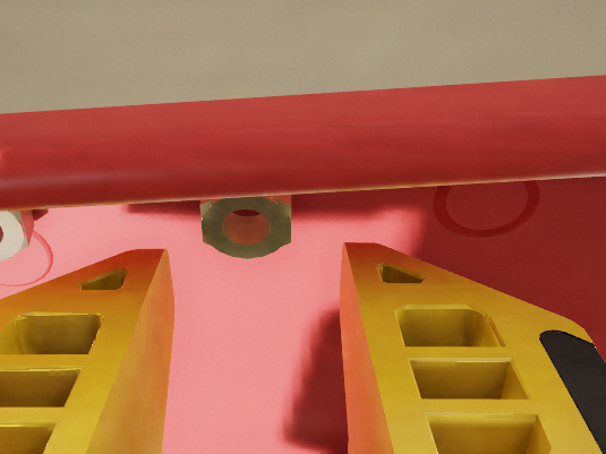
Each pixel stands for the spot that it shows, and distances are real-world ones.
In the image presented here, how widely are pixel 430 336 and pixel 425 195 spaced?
0.119 ft

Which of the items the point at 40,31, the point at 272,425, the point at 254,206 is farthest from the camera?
the point at 272,425

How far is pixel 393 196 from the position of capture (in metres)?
0.160

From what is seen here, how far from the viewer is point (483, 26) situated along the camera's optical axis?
184mm

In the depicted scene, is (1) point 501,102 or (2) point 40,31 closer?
(1) point 501,102

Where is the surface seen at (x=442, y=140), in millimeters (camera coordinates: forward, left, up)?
(109, -14, 9)

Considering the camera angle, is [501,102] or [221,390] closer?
[501,102]

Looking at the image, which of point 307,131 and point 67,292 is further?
point 67,292

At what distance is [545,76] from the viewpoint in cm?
17.3

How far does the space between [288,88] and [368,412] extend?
68 mm

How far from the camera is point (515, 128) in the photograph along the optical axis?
0.354ft

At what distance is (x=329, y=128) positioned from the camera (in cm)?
10.9

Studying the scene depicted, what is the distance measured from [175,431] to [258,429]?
16 millimetres

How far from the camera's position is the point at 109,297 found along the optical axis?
0.128 metres

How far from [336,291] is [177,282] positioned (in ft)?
0.087

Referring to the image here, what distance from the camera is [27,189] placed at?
112mm

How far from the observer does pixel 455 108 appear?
11.0cm

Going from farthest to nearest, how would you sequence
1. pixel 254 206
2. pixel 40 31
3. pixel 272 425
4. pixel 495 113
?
pixel 272 425 → pixel 40 31 → pixel 254 206 → pixel 495 113

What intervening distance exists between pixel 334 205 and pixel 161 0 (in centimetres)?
5.5

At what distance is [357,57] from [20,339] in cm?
7.9

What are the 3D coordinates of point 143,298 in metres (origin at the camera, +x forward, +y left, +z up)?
(0.128, 0.020, -0.009)

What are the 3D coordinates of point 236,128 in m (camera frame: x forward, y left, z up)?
(0.110, 0.007, 0.010)

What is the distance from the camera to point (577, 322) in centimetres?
18.1
